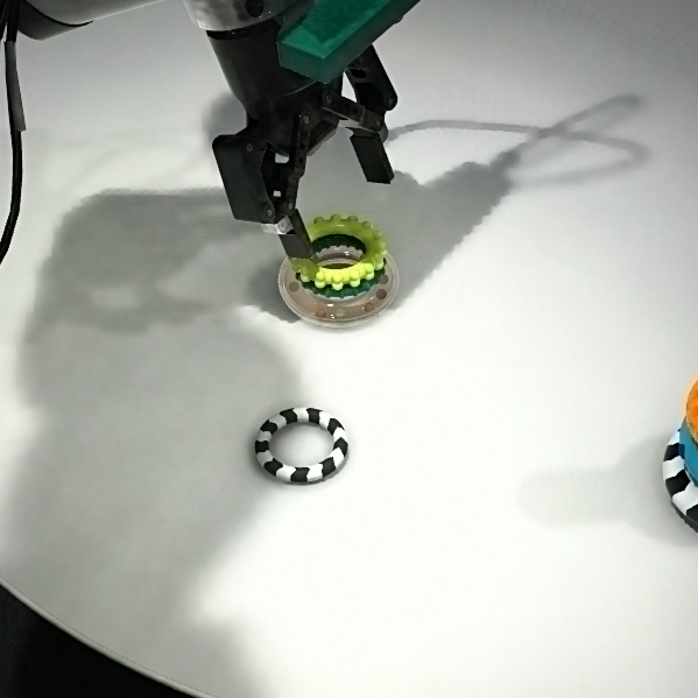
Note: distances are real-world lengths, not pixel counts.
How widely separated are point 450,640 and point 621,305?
307 mm

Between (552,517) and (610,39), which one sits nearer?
(552,517)

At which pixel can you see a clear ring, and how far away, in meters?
[332,312], 1.287 meters

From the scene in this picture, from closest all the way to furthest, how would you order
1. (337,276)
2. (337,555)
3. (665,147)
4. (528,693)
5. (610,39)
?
(528,693), (337,555), (337,276), (665,147), (610,39)

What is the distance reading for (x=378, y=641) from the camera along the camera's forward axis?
3.690 ft

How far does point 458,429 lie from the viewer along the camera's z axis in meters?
1.238

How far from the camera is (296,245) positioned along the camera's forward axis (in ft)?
4.124

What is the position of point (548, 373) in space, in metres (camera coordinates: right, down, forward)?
(0.134, 0.016, 1.271)

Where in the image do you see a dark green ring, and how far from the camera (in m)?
[324,291], 1.285 m

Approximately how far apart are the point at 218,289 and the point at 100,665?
1167 millimetres

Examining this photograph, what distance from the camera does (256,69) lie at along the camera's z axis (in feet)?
3.908

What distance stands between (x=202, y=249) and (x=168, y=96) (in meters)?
0.179

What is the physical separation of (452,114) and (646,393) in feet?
1.031

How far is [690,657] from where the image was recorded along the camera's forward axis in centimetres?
111.3

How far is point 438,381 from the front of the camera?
1267mm

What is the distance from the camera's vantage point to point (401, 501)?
119.7 centimetres

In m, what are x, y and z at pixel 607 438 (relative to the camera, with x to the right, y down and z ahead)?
(0.169, 0.059, 1.230)

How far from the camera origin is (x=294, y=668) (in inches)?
43.81

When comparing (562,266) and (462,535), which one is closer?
(462,535)
